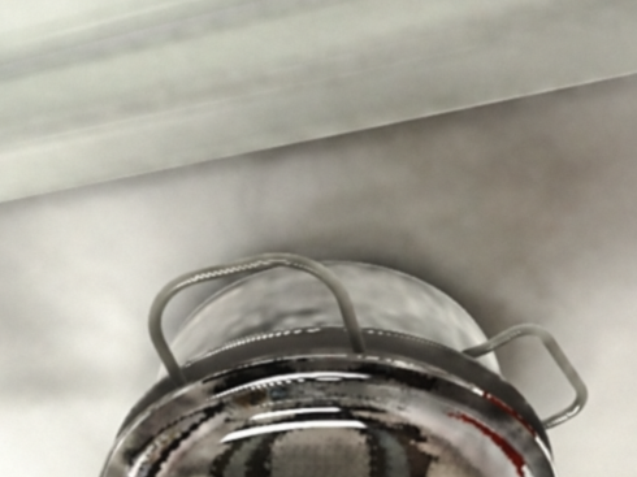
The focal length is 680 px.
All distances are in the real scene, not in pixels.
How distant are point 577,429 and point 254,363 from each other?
11.6 cm

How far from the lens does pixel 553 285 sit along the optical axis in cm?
16.3

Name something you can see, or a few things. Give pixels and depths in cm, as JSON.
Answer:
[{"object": "colander", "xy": [154, 309], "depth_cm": 11.8}]

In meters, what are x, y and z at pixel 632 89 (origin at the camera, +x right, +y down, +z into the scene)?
(0.062, -0.029, 0.140)

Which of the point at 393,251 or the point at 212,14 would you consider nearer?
the point at 212,14

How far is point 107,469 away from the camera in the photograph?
12.9cm

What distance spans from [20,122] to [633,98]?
115 millimetres

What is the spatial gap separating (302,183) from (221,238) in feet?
0.08

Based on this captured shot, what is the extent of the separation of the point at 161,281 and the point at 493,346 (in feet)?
0.26

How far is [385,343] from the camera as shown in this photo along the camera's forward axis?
12.5cm

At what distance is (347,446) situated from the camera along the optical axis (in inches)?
4.53

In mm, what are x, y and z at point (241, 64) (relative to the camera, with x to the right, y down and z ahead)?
(-12, -27, 111)

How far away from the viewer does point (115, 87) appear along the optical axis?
4.52 inches

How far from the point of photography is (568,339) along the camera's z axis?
0.562 feet

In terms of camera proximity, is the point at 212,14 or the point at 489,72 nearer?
the point at 489,72

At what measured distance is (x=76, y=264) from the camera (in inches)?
6.29

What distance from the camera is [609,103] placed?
0.465 ft

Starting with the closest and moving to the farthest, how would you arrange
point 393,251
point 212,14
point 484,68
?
point 484,68 < point 212,14 < point 393,251
